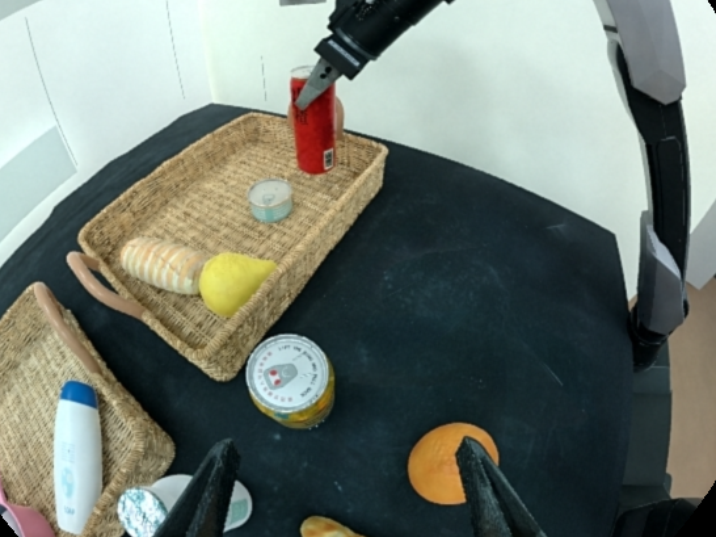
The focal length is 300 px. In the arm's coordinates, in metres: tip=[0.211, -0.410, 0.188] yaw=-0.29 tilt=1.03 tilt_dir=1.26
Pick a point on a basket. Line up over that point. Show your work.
Basket: pixel (207, 226)
Going straight down, the gripper lands at: (341, 462)
Gap right in the image ~ -0.187 m
Gap up in the image ~ 0.274 m
Image right, in the arm's axes = (cos(yaw), sin(yaw)) = (cos(-0.29), sin(-0.29)) = (0.958, -0.286)
Image up, in the arm's axes = (-sin(yaw), cos(yaw)) = (0.286, 0.958)
Move = gap right * image right + gap up * image up = -0.187 * (0.958, -0.286) + 0.274 * (0.286, 0.958) = (-0.101, 0.316) m
Target = tip + move = (0.211, -0.410) + (-0.101, 0.316) = (0.110, -0.094) m
Length of the move = sqrt((-0.101)**2 + 0.316**2) = 0.332 m
Lined up before the move (within 0.02 m)? 0.332 >= 0.02, so no
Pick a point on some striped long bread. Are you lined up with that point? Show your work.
Striped long bread: pixel (188, 267)
Going straight down, the gripper lands at: (341, 462)
Gap right in the image ~ -0.165 m
Gap up in the image ~ 0.173 m
Image right, in the arm's axes = (cos(yaw), sin(yaw)) = (cos(-0.29), sin(-0.29)) = (0.958, -0.286)
Image up, in the arm's axes = (-sin(yaw), cos(yaw)) = (0.286, 0.958)
Move = gap right * image right + gap up * image up = -0.165 * (0.958, -0.286) + 0.173 * (0.286, 0.958) = (-0.109, 0.213) m
Target = tip + move = (0.211, -0.410) + (-0.109, 0.213) = (0.102, -0.197) m
Length of the move = sqrt((-0.109)**2 + 0.213**2) = 0.239 m
Lined up (within 0.02 m)? 0.239 >= 0.02, so no
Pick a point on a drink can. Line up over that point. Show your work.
Drink can: pixel (319, 156)
Going straight down, the gripper lands at: (341, 462)
Gap right in the image ~ -0.032 m
Gap up in the image ~ 0.328 m
Image right, in the arm's axes = (cos(yaw), sin(yaw)) = (cos(-0.29), sin(-0.29)) = (0.958, -0.286)
Image up, in the arm's axes = (-sin(yaw), cos(yaw)) = (0.286, 0.958)
Move = gap right * image right + gap up * image up = -0.032 * (0.958, -0.286) + 0.328 * (0.286, 0.958) = (0.063, 0.323) m
Target = tip + move = (0.211, -0.410) + (0.063, 0.323) = (0.274, -0.087) m
Length of the move = sqrt(0.063**2 + 0.323**2) = 0.329 m
Lined up before the move (within 0.02 m)? 0.329 >= 0.02, so no
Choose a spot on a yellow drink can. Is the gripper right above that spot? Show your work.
Yellow drink can: pixel (299, 393)
Going straight down, the gripper lands at: (341, 462)
Gap right in the image ~ -0.029 m
Gap up in the image ~ 0.045 m
Image right, in the arm's axes = (cos(yaw), sin(yaw)) = (cos(-0.29), sin(-0.29)) = (0.958, -0.286)
Image up, in the arm's axes = (-sin(yaw), cos(yaw)) = (0.286, 0.958)
Move = gap right * image right + gap up * image up = -0.029 * (0.958, -0.286) + 0.045 * (0.286, 0.958) = (-0.015, 0.051) m
Target = tip + move = (0.211, -0.410) + (-0.015, 0.051) = (0.196, -0.359) m
Length of the move = sqrt((-0.015)**2 + 0.051**2) = 0.053 m
Lined up (within 0.02 m)? 0.053 >= 0.02, so no
